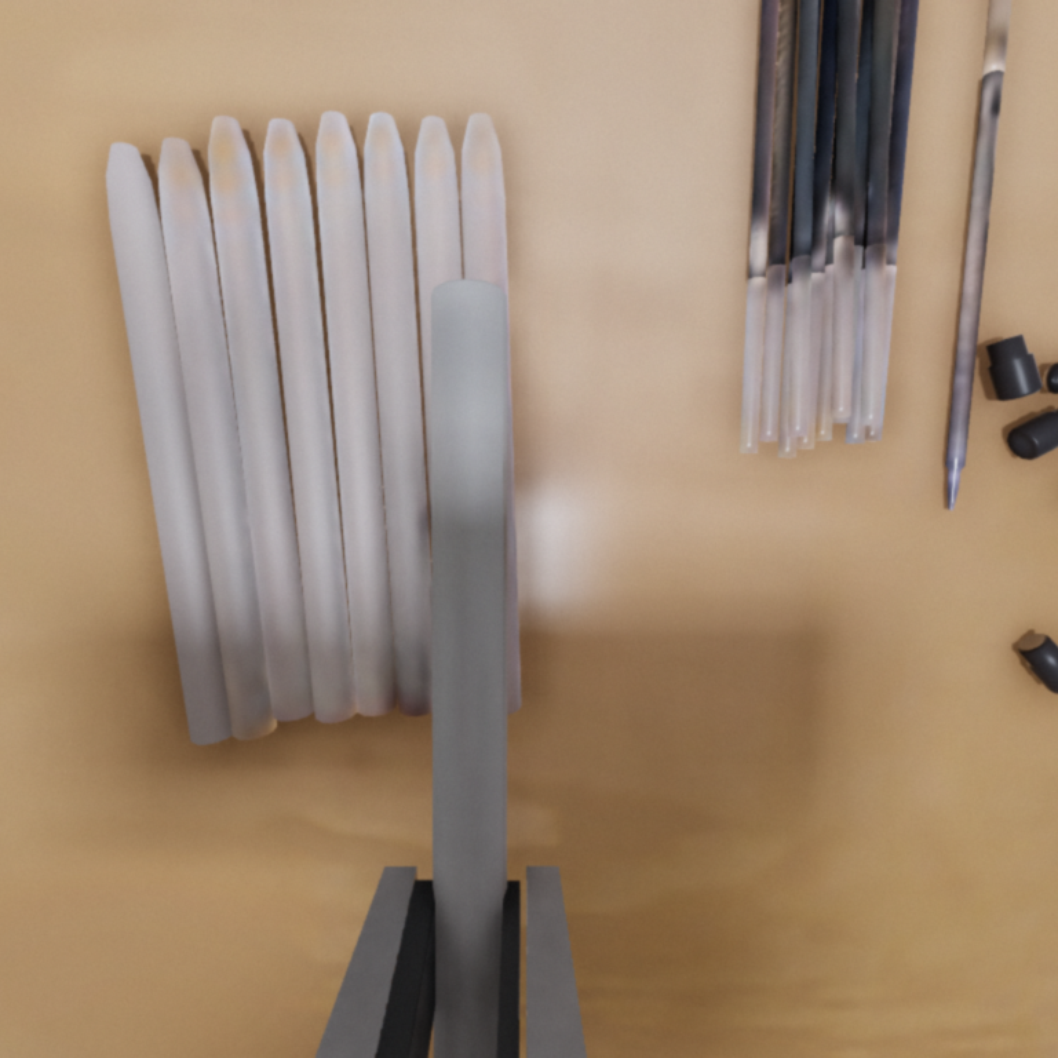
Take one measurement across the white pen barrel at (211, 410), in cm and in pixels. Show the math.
True size ≈ 12.3 cm
Edges: (175, 137), (255, 738)
Apparent size = √((255 - 175)² + (738 - 137)²) = 606 px
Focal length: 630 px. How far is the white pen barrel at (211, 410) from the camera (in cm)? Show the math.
Depth = focal length × true size / apparent size = 630 × 12.3 / 606 = 12.8 cm
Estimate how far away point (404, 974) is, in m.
0.07
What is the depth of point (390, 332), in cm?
12.8
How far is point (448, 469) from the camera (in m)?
0.07
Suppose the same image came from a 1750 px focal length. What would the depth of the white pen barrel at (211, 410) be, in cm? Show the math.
Depth = focal length × true size / apparent size = 1750 × 12.3 / 606 = 35.5 cm
